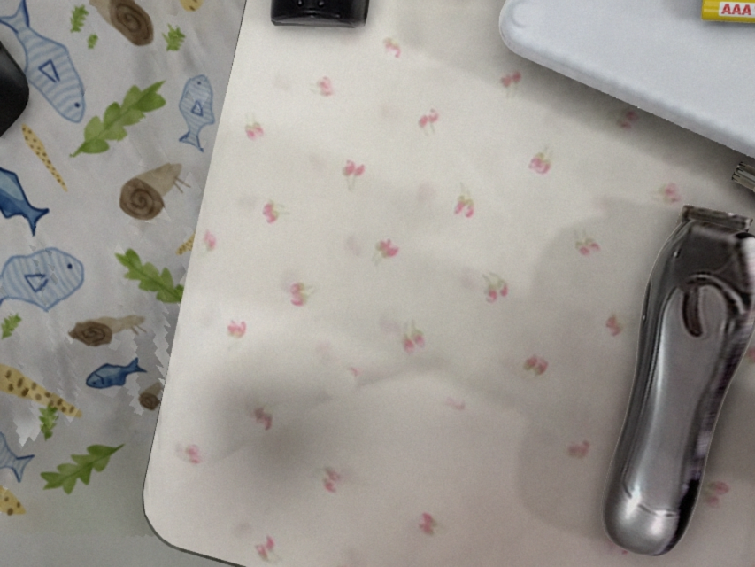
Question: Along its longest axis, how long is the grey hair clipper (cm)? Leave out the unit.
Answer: 13.2

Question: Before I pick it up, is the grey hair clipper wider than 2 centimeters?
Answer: yep

